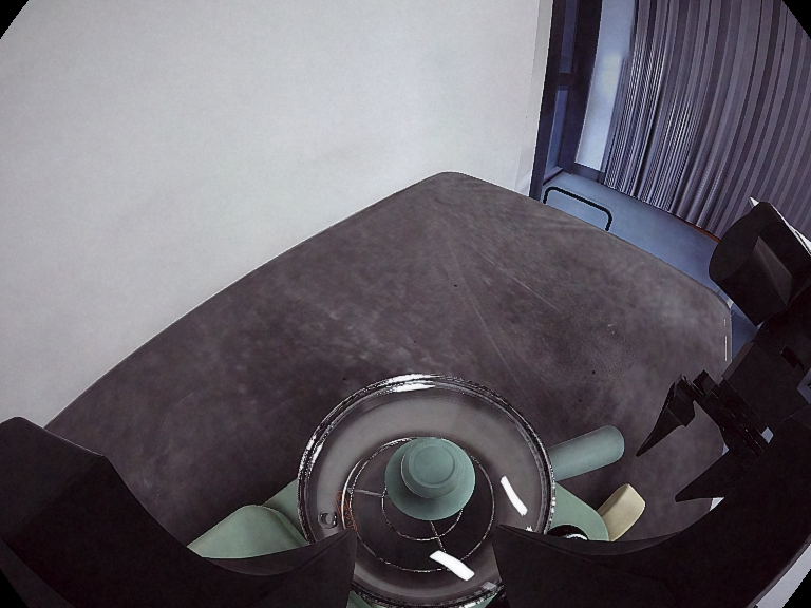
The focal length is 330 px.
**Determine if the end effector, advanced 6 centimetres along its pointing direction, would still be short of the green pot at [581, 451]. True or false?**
True.

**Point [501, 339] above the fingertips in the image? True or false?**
True.

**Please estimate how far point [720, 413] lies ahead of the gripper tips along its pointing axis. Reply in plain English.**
Point [720, 413] lies ahead of the gripper tips, along the gripper axis, by 4 centimetres.

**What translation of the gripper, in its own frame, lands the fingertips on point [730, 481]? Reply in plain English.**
In the tool frame, the offset from the fingertips to point [730, 481] is 23 centimetres right, 5 centimetres down and 2 centimetres forward.

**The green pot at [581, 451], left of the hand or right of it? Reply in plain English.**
Aligning the TCP with the green pot at [581, 451] requires a shift to the right.

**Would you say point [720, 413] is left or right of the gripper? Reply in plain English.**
To grasp point [720, 413], the jaws have to slide right.

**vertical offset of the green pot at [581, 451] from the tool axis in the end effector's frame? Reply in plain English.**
For the arm to point straight at the green pot at [581, 451], its up/down shift in the gripper frame is 4 centimetres down.

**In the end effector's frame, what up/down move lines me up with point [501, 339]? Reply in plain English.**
In gripper coordinates, the vertical correction needed to align with point [501, 339] is 4 centimetres down.

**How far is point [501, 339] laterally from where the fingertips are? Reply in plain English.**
With respect to the gripper tips, the lateral displacement of point [501, 339] is 12 centimetres right.

